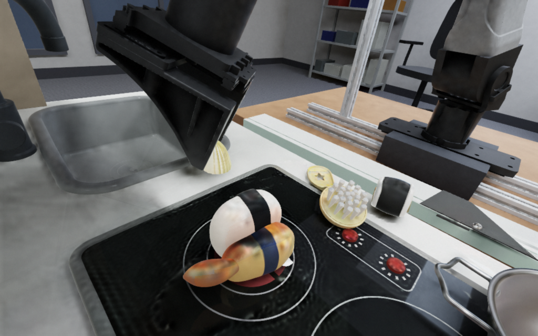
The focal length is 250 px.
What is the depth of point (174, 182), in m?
0.238
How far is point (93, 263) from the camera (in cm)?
15.4
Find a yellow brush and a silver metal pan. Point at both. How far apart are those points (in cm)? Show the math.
Yellow brush: pixel (350, 204), depth ≈ 19.0 cm
Silver metal pan: pixel (522, 303), depth ≈ 14.8 cm
Gap across the image ≈ 10.4 cm
Depth gap = 19.0 - 14.8 = 4.2 cm
Total distance = √(gap across the image² + depth gap²) = √(10.4² + 4.2²) = 11.2 cm
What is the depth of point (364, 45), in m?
0.482
